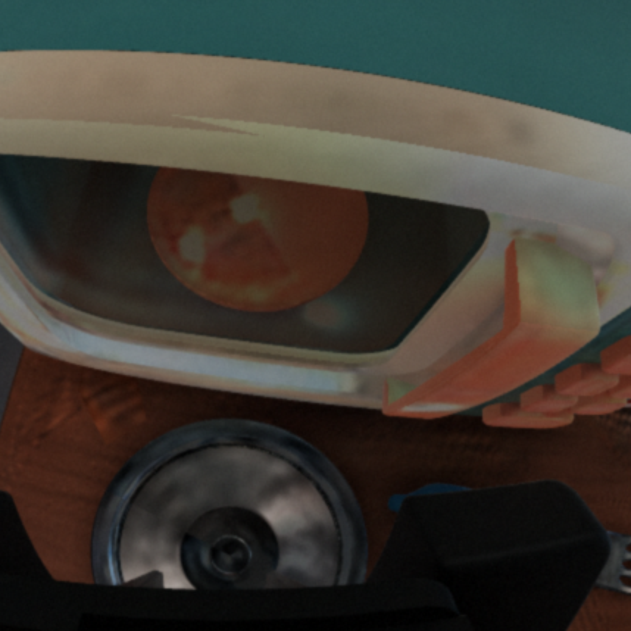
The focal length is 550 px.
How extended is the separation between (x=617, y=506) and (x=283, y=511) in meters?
0.15

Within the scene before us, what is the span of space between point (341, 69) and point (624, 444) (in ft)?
0.75

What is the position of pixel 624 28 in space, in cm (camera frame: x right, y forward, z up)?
(6.3, 8.7, 5.3)

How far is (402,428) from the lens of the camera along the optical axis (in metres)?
0.21

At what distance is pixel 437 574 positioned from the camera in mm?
44

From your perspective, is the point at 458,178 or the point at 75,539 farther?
the point at 75,539

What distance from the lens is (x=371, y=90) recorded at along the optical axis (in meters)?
0.07

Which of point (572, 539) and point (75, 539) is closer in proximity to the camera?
point (572, 539)

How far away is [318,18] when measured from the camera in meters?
0.07

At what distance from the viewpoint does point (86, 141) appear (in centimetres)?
6.8

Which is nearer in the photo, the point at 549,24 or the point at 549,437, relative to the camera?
the point at 549,24

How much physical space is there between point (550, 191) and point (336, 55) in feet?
0.12

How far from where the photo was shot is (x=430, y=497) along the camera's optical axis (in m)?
0.05

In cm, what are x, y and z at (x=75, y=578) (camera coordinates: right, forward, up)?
(-8.3, 17.2, -9.7)

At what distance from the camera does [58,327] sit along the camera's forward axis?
15.6 cm

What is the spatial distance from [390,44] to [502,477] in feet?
0.61

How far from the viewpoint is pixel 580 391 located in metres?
0.15
